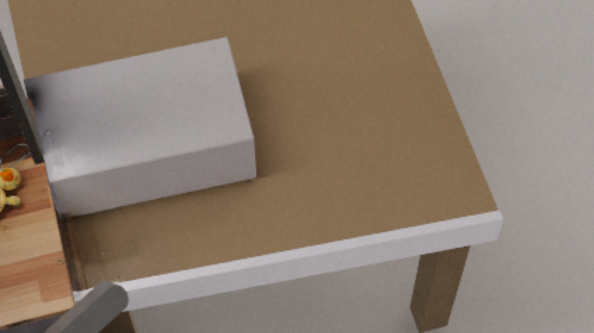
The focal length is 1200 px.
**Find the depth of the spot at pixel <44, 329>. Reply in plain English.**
Looks like 1.45 metres.

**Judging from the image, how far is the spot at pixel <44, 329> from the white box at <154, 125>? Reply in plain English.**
0.29 metres or so.

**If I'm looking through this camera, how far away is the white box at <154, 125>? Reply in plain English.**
1.52 metres.

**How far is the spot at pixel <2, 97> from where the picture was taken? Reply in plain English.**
1.41 metres.

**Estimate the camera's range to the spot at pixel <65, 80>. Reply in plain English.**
Estimated at 1.55 metres.

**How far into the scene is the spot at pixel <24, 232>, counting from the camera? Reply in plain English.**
It's about 1.43 metres away.

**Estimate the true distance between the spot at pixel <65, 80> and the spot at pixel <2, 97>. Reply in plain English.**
Close to 0.15 metres.

